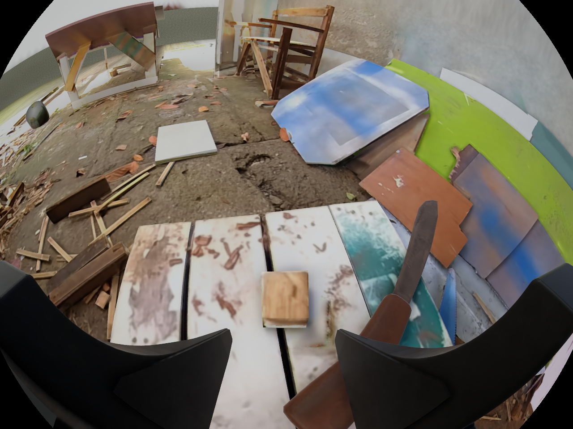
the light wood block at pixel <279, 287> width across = 1.5 inches
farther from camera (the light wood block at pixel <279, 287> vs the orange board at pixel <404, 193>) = The orange board
